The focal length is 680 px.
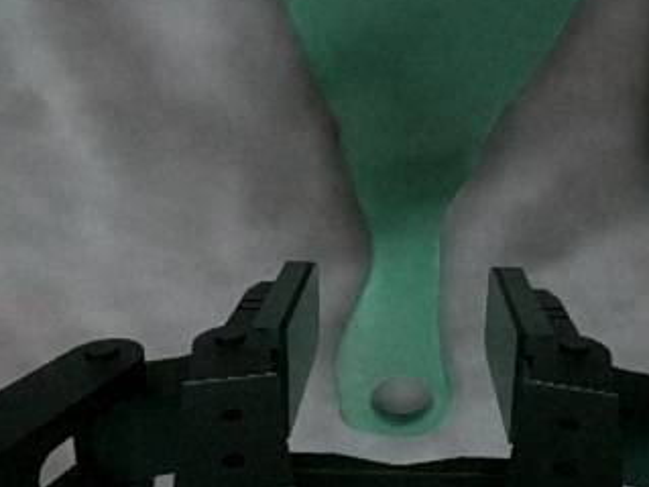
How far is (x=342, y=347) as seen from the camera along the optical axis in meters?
0.188

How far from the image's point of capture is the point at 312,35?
5.27 inches

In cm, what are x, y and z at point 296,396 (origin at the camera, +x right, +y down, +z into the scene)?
(-0.5, 2.9, 13.2)

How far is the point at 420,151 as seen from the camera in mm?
147

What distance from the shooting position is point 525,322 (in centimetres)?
12.0

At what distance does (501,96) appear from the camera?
137 millimetres

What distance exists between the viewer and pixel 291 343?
0.412 feet

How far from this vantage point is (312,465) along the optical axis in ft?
0.282

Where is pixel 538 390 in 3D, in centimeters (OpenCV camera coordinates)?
(2.8, 1.9, 8.7)

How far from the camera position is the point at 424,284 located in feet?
0.559

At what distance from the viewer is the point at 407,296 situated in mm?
174

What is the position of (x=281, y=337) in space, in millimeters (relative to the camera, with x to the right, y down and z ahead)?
(-7, 16, 121)
